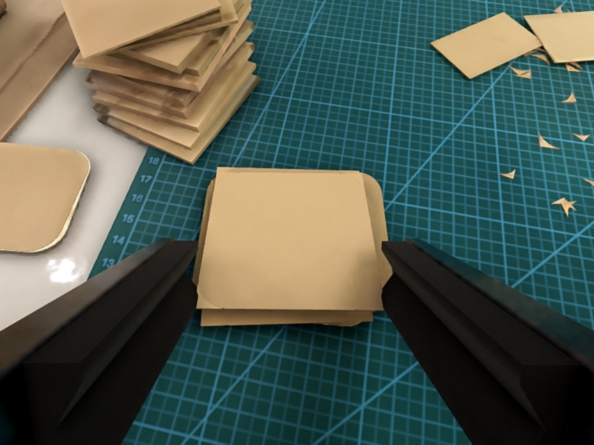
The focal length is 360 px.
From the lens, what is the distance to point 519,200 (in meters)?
0.159

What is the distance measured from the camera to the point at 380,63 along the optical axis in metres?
0.194

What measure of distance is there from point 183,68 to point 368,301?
11.7cm

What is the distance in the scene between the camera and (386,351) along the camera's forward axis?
12.9 cm

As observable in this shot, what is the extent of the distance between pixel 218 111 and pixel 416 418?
0.147 metres

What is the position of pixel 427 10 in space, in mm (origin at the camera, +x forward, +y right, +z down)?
(216, 77, -125)

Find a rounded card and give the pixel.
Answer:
(13, 176)

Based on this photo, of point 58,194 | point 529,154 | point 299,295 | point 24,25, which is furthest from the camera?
point 24,25

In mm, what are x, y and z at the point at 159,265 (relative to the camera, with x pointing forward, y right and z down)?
(86, -34, 10)

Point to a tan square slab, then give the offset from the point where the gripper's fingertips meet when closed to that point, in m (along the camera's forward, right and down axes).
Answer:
(180, 50), offset (0.027, -0.046, -0.086)

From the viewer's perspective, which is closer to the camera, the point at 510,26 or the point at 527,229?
the point at 527,229

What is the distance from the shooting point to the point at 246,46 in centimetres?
18.1

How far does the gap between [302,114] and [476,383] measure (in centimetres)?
14.2

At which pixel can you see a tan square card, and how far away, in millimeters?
(273,268), 119 millimeters

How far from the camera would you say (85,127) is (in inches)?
6.77

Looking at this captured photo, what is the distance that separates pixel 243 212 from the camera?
5.23 inches

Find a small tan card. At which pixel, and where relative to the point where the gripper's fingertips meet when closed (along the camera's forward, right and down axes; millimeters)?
[574,46], offset (81, 152, -110)

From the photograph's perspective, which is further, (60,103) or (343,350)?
(60,103)

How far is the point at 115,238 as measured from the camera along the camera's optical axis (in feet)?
0.471

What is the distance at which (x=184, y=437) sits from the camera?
4.49 inches

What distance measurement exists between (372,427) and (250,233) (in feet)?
0.249
